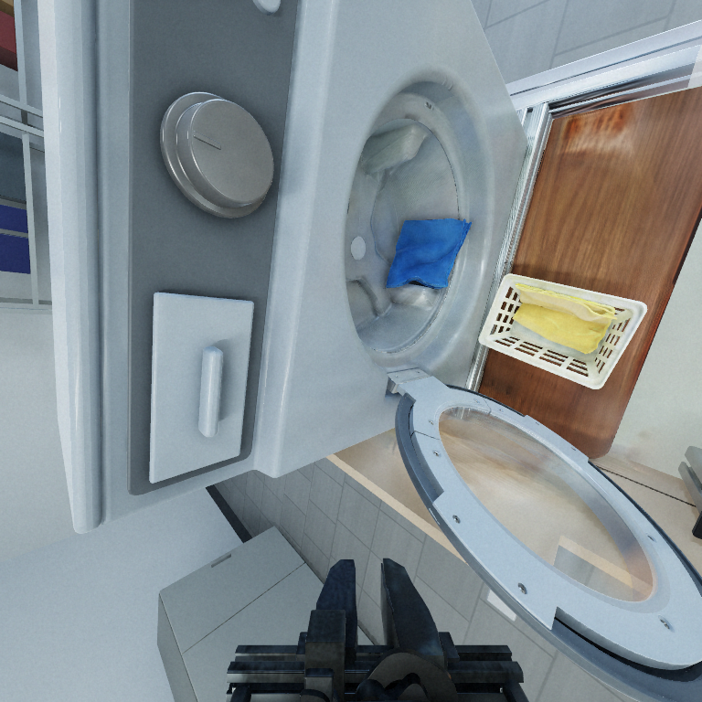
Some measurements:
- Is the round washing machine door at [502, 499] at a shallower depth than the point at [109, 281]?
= no
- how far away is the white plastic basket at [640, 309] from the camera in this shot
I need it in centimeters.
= 30.2
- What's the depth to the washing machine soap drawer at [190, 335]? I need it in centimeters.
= 14.5
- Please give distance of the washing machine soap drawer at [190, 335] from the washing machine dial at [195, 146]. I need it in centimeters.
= 8.2
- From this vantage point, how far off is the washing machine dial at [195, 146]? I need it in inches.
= 4.5
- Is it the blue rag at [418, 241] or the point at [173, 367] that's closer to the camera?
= point at [173, 367]
